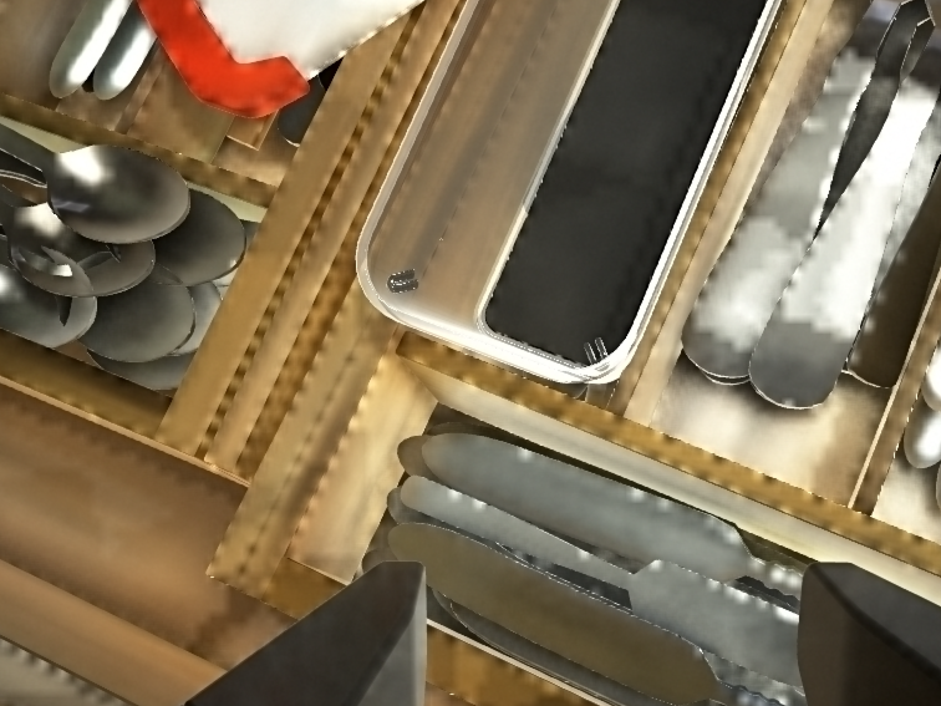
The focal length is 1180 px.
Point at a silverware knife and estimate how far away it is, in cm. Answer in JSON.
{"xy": [654, 659], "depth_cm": 31.3}
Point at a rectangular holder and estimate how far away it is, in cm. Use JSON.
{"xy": [534, 269], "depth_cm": 34.8}
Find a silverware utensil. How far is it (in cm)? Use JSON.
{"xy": [853, 242], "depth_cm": 34.2}
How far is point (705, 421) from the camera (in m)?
0.36
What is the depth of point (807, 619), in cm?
10.7
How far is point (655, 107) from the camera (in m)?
0.35
